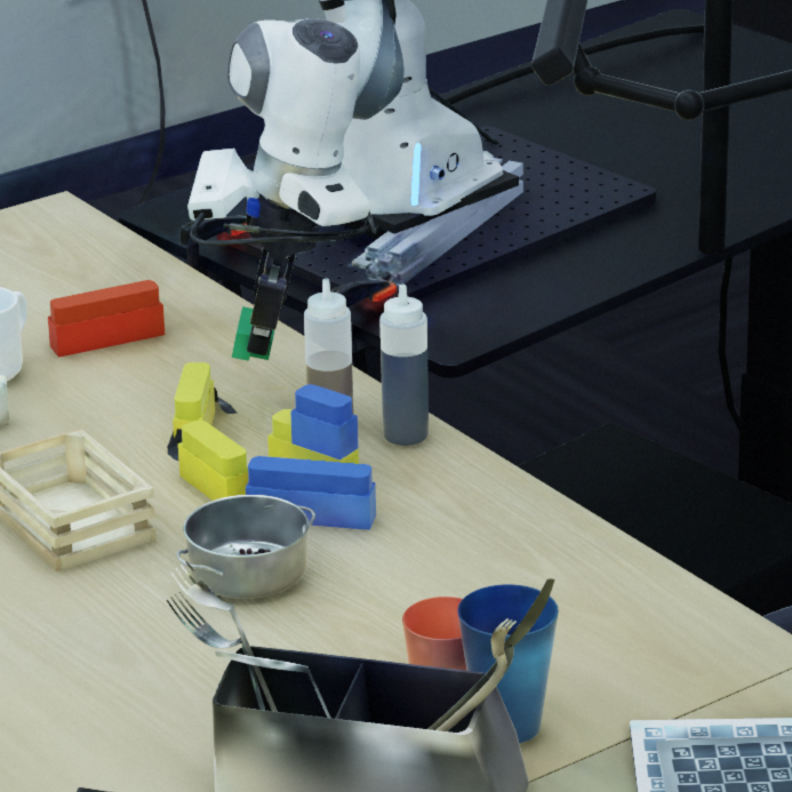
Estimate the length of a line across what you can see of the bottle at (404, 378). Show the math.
Real size ≈ 4.8 cm
Edges: (381, 379), (428, 378)
Size in pixels = √((428 − 381)² + (379 − 378)²) = 47 px
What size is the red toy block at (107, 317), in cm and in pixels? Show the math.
Real size ≈ 13.1 cm
Edges: (49, 329), (163, 306)
Size in pixels = √((163 − 49)² + (329 − 306)²) = 116 px
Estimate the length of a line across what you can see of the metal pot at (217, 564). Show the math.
Real size ≈ 12.3 cm
Edges: (185, 535), (307, 557)
Size in pixels = √((307 − 185)² + (557 − 535)²) = 124 px
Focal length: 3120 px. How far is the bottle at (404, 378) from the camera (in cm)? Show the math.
Depth = focal length × real size / size in pixels = 3120 × 4.8 / 47 = 318.6 cm
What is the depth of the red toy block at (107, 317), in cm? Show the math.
Depth = focal length × real size / size in pixels = 3120 × 13.1 / 116 = 352.3 cm
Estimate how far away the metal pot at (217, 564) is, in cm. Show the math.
Depth = focal length × real size / size in pixels = 3120 × 12.3 / 124 = 309.5 cm
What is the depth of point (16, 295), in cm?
339.3
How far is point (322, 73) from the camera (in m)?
3.129
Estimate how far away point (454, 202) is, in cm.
366.4
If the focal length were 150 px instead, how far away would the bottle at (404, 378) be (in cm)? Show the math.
Depth = focal length × real size / size in pixels = 150 × 4.8 / 47 = 15.3 cm
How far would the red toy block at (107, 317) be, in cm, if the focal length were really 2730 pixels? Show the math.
Depth = focal length × real size / size in pixels = 2730 × 13.1 / 116 = 308.3 cm
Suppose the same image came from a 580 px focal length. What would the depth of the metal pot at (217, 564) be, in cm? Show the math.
Depth = focal length × real size / size in pixels = 580 × 12.3 / 124 = 57.5 cm
